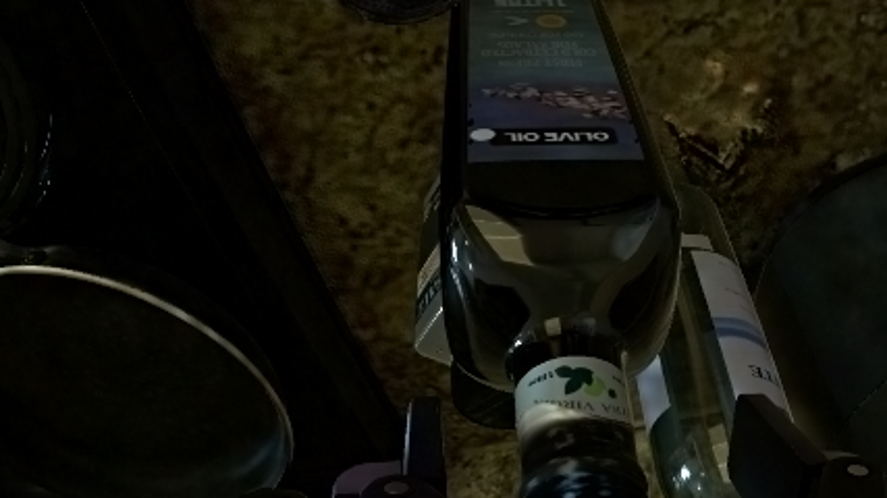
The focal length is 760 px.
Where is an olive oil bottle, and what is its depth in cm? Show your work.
Location: (528, 117)
Opposite edges: (438, 235), (680, 235)
Size in pixels = 680 - 438 = 242 px
Actual size ≈ 7.0 cm
Depth = focal length · actual size / size in pixels = 760 · 7.0 / 242 = 22.0 cm
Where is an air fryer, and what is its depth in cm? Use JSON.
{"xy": [873, 285], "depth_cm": 37.5}
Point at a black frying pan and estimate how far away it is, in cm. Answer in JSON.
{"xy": [140, 357], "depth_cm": 47.2}
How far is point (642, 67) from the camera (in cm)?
40.6
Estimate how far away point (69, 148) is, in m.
0.36
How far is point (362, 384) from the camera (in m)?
0.57
